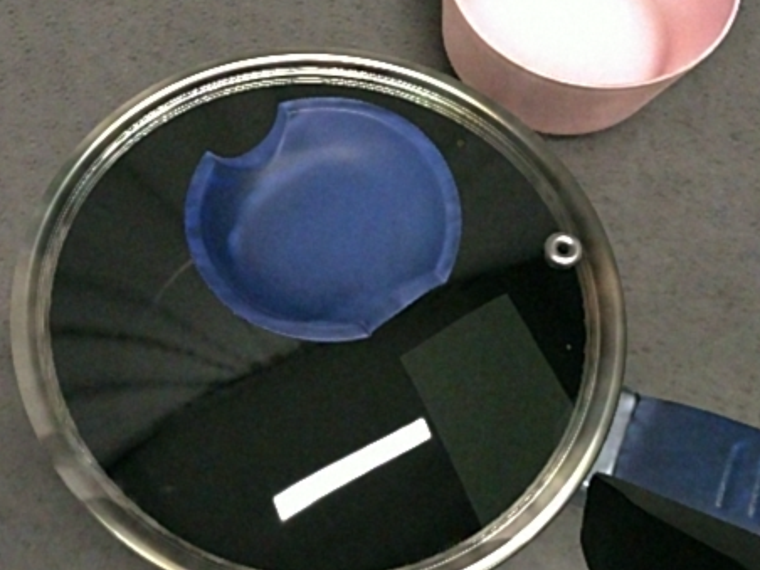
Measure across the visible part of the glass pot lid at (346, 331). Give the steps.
True span ≈ 17.1 cm
Edges: (10, 331), (627, 331)
Apparent span = 627 - 10 = 617 px
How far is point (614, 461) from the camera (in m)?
0.21
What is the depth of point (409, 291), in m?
0.17
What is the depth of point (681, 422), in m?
0.21
